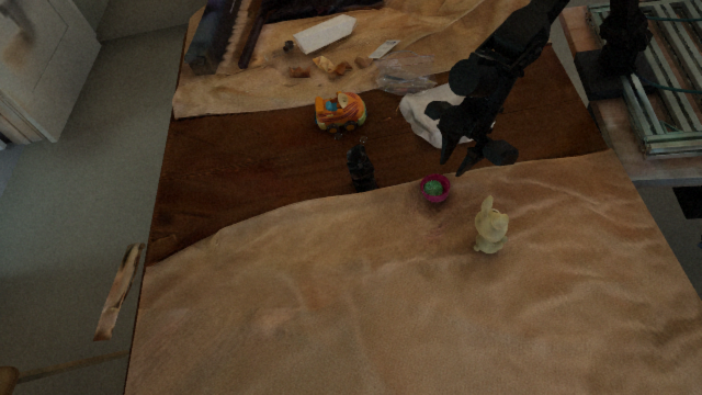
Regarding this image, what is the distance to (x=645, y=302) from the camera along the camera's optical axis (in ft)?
2.54

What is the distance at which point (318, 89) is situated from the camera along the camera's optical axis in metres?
1.22

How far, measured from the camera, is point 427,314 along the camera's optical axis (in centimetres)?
82.8

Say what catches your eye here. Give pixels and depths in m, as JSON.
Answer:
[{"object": "white paper box", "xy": [335, 24], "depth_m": 1.255}, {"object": "pink cup", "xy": [441, 177], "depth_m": 0.955}, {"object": "orange toy car", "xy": [339, 105], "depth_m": 1.097}, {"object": "clear plastic bag", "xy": [409, 72], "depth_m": 1.120}, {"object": "long black box", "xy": [216, 29], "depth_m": 1.340}, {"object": "bunny toy", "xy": [489, 227], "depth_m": 0.802}]

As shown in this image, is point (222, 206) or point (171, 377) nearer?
point (171, 377)

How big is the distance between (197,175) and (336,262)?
441mm

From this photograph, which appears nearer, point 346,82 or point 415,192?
point 415,192

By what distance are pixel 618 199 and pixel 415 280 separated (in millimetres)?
416

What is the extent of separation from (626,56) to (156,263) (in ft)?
3.68

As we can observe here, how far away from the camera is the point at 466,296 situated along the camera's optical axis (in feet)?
2.74

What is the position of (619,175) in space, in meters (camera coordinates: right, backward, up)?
(0.525, -0.916, 0.044)

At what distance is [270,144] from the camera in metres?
1.14

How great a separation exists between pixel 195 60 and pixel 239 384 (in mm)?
865

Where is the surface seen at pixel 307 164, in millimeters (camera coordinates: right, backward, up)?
(-101, -1086, 78)

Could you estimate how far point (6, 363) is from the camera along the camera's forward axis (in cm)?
178.6

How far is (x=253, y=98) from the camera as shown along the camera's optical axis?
122.5 cm

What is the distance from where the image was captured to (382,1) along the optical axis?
136.0 cm

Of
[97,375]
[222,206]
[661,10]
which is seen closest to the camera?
[222,206]
